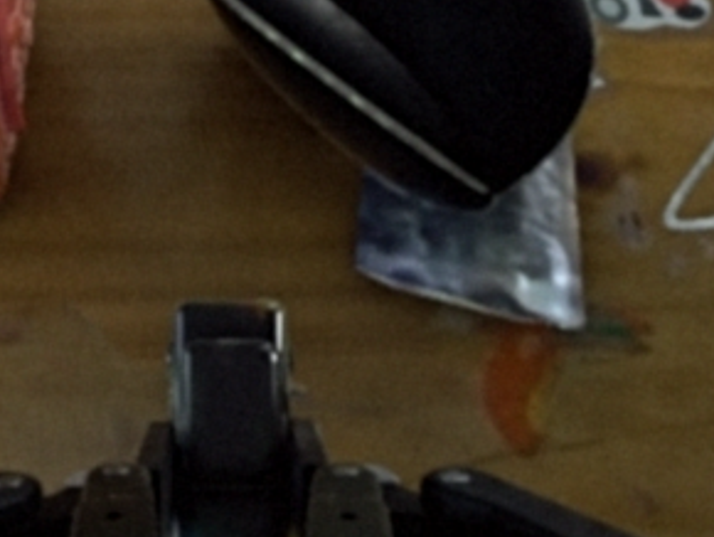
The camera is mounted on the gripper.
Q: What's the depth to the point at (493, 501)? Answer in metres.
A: 0.12 metres or so.
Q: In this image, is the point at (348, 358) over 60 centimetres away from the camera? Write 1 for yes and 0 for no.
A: 0
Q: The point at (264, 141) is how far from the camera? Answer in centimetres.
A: 29 centimetres from the camera.
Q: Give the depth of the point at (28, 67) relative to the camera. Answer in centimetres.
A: Looks like 28 centimetres.
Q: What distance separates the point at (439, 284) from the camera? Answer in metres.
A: It's roughly 0.24 metres from the lens.
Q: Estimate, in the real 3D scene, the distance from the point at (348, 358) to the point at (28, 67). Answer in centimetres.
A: The distance is about 19 centimetres.
